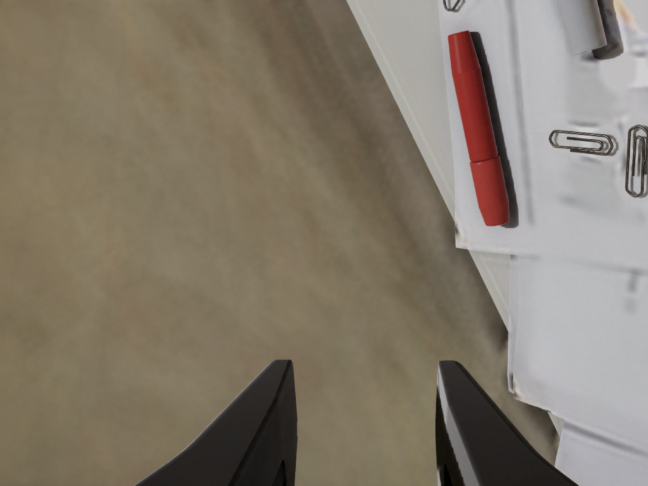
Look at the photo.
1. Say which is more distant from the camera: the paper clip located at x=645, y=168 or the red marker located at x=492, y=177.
the red marker
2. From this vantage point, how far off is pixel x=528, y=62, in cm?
26.6 centimeters
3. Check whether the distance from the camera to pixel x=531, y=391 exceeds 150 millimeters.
yes
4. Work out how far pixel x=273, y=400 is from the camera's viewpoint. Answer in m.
0.099 meters
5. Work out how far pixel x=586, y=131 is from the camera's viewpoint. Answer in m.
0.258 meters
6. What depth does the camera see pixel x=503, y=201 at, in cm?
28.5 centimeters
